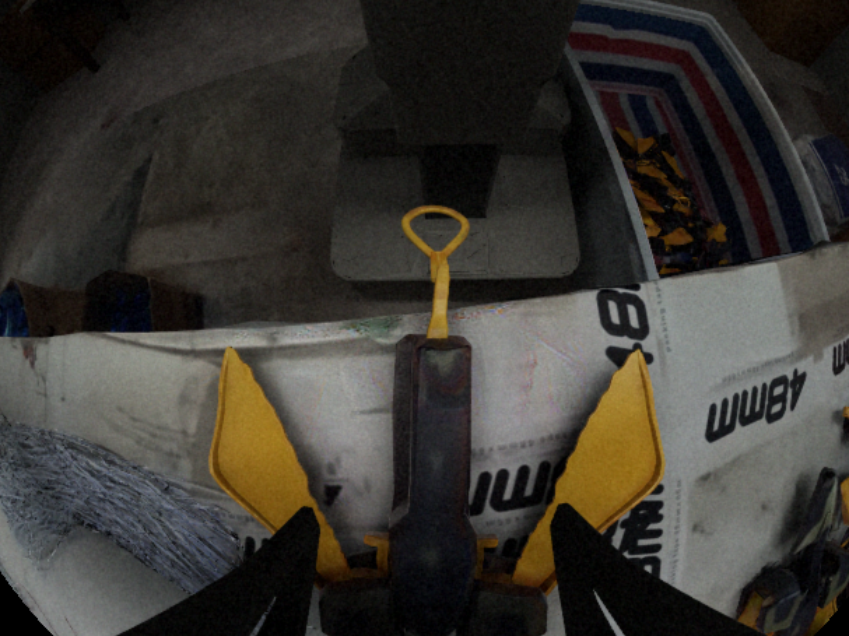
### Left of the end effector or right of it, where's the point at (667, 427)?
right

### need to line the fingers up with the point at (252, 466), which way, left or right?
left

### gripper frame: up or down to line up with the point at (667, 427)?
down

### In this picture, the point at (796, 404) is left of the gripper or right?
right

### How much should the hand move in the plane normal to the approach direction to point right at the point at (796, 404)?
right by 23.8 cm and down by 2.4 cm

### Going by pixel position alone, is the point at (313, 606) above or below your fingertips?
below

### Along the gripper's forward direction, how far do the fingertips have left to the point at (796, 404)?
4.3 cm

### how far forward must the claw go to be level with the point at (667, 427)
5.1 cm

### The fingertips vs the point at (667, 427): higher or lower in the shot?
lower

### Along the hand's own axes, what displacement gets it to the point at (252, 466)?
left by 8.1 cm, down by 2.1 cm and forward by 3.5 cm

